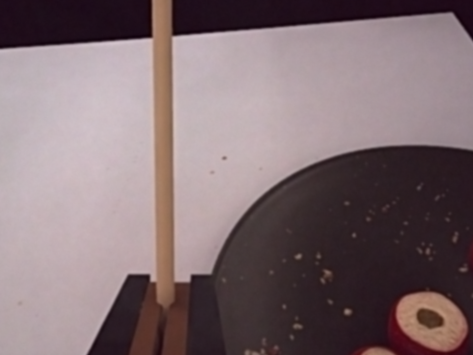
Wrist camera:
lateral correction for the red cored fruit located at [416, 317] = right
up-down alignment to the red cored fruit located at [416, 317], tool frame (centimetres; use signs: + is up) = -5.3
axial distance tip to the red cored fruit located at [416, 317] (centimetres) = 9.9
